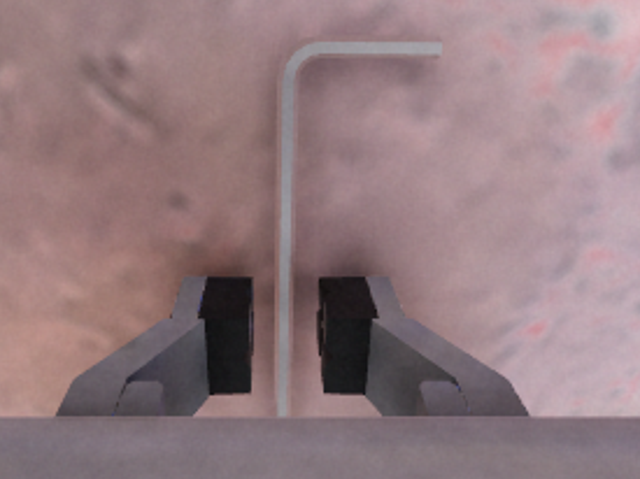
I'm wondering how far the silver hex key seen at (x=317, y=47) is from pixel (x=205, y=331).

56 millimeters or so.

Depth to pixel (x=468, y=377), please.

Approximately 80 millimeters.

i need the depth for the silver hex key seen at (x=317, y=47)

About 90 millimeters from the camera.

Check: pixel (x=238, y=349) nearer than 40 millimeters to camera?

nope

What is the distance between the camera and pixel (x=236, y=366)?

Close to 97 millimeters.

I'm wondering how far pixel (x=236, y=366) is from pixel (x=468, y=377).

42 millimeters or so.

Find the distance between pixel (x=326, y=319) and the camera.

Around 94 millimeters.

